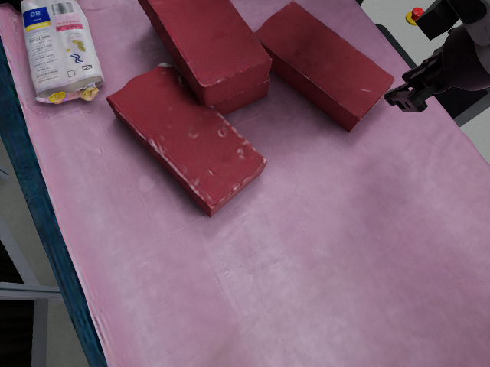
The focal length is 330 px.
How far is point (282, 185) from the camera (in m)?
0.54
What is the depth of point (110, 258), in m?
0.47
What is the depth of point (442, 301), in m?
0.50
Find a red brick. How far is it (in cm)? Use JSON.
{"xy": [325, 82], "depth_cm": 55.1}
